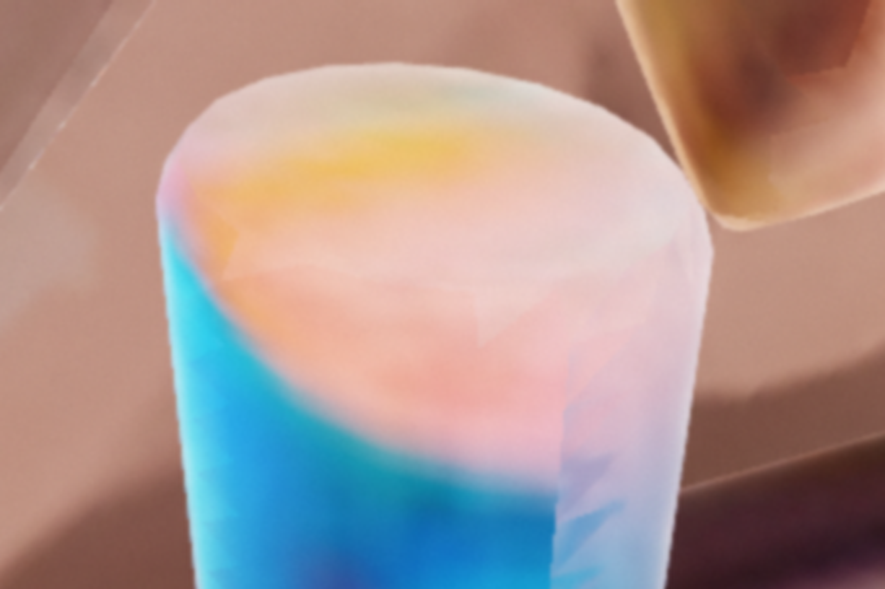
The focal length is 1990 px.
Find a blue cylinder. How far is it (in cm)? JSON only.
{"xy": [442, 489], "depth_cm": 14.3}
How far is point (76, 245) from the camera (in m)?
0.209
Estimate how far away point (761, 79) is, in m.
0.178
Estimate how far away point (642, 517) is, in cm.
15.3
